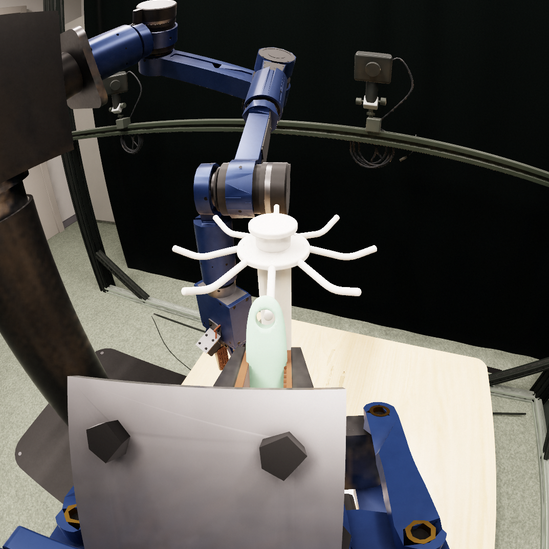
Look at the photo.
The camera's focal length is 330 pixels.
| point column 536, row 443 farther than point column 276, row 262 by (inches) | 30 |
| 3D dist the white stand seen at column 269, row 257 to point column 383, row 192 (inches) | 47 |
| depth of the white stand seen at column 269, row 257 (inches) | 7 |
| depth reading for point column 402, row 403 (inches) | 22 |
| point column 349, row 277 depth estimate (inches) | 59 |
| camera distance point column 383, row 192 minus point column 113, row 30 (inches) | 30 |
